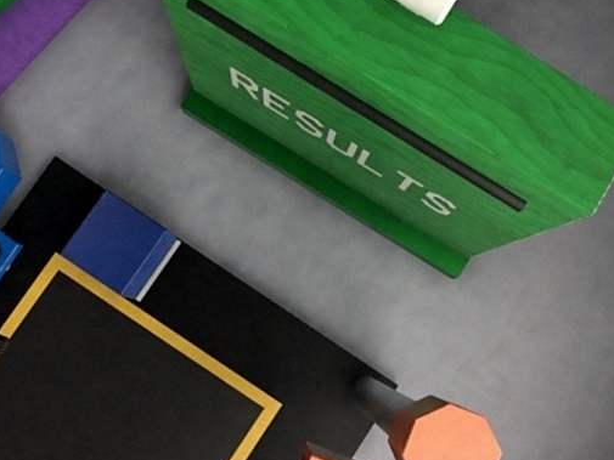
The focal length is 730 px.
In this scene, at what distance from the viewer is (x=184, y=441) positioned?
0.29 meters

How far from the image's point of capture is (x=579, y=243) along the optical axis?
1.035 ft

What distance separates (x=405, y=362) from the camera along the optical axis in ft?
1.00

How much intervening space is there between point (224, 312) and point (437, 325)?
0.09m

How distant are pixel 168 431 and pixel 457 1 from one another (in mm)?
224

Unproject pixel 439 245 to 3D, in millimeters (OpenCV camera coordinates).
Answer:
(55, 7, 302)

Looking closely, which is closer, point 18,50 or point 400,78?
point 400,78

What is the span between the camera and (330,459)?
0.16 metres

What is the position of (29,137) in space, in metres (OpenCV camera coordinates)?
(-0.118, -0.039, 0.310)

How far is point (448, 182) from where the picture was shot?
226 millimetres

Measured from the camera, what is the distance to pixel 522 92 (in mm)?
187

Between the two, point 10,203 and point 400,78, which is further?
point 10,203

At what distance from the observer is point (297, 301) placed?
1.005 feet

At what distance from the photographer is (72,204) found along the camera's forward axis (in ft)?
0.99

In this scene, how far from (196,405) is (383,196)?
0.11 meters

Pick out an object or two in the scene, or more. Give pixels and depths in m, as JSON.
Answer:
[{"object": "blue block", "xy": [106, 251], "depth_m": 0.271}]

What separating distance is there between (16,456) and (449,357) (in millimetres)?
181

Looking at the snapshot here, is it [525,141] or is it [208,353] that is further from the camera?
[208,353]
